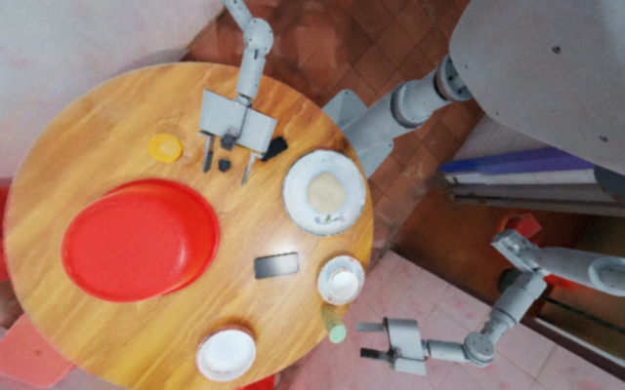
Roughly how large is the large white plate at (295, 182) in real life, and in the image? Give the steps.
True size: about 33.8 cm
Edges: (324, 150), (324, 236)
Size in pixels = 236 - 150 = 86 px
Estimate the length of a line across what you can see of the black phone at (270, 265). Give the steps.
True size: about 16.9 cm
Edges: (254, 269), (298, 261)
Size in pixels = sqrt((298 - 254)^2 + (269 - 261)^2) = 45 px
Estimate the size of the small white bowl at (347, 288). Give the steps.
True size: about 11.5 cm
Edges: (329, 284), (358, 284)
Size in pixels = 358 - 329 = 29 px
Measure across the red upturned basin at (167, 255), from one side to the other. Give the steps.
True size: about 36.8 cm
Edges: (120, 185), (157, 296)
Size in pixels = sqrt((157 - 120)^2 + (296 - 185)^2) = 117 px
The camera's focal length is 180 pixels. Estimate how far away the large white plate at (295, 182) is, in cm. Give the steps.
Distance = focal length * true size / size in pixels = 180 * 33.8 / 86 = 70.7 cm
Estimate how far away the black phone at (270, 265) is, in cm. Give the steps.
Distance = focal length * true size / size in pixels = 180 * 16.9 / 45 = 67.6 cm
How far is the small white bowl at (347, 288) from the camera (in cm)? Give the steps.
Distance = focal length * true size / size in pixels = 180 * 11.5 / 29 = 71.4 cm
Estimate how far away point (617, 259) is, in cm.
35.1
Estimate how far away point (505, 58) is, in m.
0.21
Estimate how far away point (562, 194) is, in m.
1.06
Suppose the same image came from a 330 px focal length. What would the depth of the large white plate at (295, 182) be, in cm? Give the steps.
Distance = focal length * true size / size in pixels = 330 * 33.8 / 86 = 129.7 cm
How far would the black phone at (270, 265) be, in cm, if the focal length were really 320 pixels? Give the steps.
Distance = focal length * true size / size in pixels = 320 * 16.9 / 45 = 120.2 cm
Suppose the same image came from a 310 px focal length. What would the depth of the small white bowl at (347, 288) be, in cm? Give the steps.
Distance = focal length * true size / size in pixels = 310 * 11.5 / 29 = 122.9 cm
